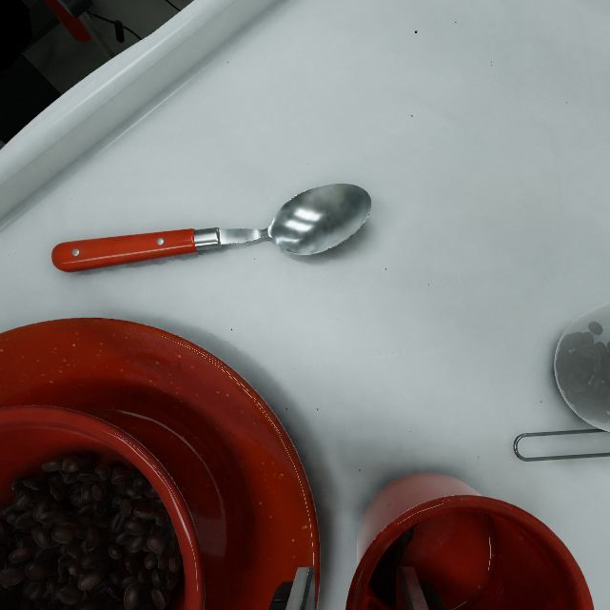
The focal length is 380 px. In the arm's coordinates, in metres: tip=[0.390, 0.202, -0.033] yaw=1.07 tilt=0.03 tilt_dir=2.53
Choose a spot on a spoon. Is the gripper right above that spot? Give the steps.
Spoon: pixel (332, 208)
Spot straight below the gripper: (353, 535)
Error right in the image ≈ -0.013 m
Error up in the image ≈ 0.191 m
Image right, in the arm's axes = (cos(yaw), sin(yaw)) = (cos(1.07), sin(1.07)) = (0.480, 0.877)
Image up, in the arm's axes = (-sin(yaw), cos(yaw)) = (-0.877, 0.480)
Move = error right · image right + error up · image up = -0.013 · (0.480, 0.877) + 0.191 · (-0.877, 0.480) = (-0.174, 0.080) m
Target = tip + move = (0.390, 0.202) + (-0.174, 0.080) = (0.216, 0.282) m
Length of the move = √((-0.174)² + 0.080²) = 0.192 m
Lined up (within 0.02 m)? 0.192 ≥ 0.02, so no
